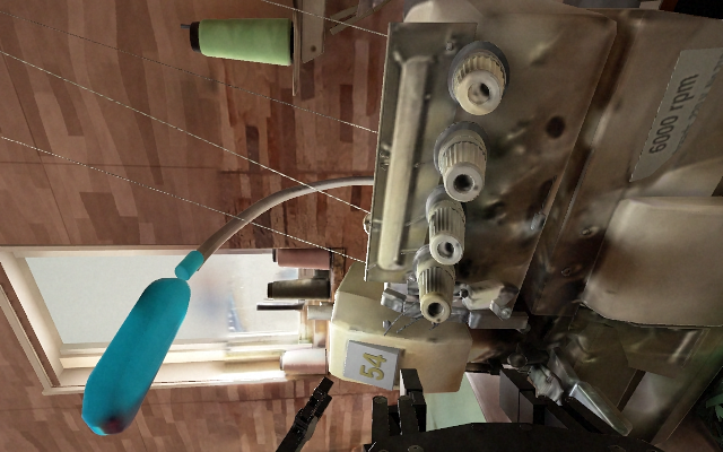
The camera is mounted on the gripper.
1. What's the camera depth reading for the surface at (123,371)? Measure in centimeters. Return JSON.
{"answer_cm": 16.7}
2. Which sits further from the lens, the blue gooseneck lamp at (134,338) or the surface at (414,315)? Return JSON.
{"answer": "surface at (414,315)"}
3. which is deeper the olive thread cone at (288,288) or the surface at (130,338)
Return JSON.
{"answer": "olive thread cone at (288,288)"}
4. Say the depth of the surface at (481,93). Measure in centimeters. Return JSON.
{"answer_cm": 14.9}
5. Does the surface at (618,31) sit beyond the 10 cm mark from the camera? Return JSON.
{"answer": true}
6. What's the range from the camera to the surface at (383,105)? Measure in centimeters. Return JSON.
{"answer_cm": 18.8}
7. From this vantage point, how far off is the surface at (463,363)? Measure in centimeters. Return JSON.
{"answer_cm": 24.1}
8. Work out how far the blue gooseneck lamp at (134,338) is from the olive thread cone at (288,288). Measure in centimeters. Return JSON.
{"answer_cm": 60.7}
